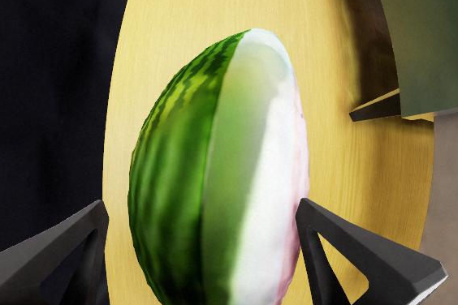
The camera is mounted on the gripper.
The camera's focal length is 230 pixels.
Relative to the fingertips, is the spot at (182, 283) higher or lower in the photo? Lower.
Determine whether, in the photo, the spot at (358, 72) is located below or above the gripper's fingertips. Above.
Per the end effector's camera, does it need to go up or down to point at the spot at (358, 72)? Up.
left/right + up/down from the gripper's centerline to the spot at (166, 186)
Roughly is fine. Left: 0.02 m, up: 0.00 m.
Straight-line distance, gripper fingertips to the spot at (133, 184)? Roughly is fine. 0.07 m.
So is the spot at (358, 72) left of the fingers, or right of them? Right.
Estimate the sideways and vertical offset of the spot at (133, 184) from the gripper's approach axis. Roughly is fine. Left: 0.05 m, down: 0.02 m.
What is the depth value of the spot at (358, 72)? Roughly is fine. 0.26 m.
